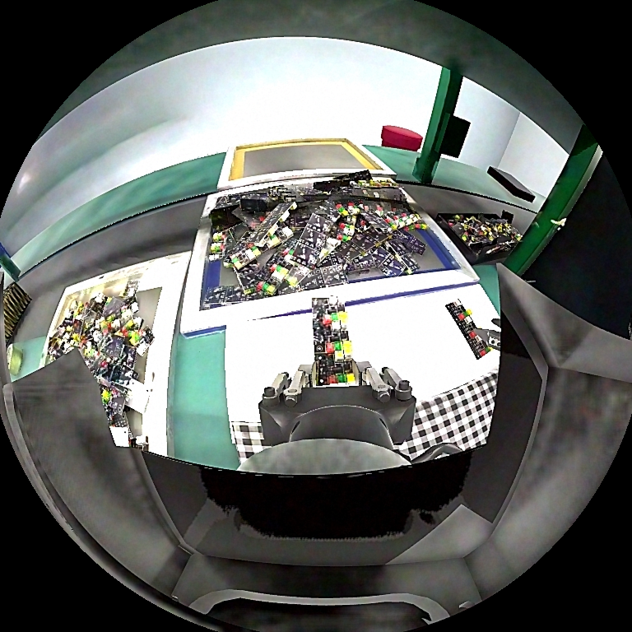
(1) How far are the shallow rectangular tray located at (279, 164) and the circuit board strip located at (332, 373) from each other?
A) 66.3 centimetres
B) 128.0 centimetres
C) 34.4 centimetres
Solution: A
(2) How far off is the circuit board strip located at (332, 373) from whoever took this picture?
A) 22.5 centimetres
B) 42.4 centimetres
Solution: A
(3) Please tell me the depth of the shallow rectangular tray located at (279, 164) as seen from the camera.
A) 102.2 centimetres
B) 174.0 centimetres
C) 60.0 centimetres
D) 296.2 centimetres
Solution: C
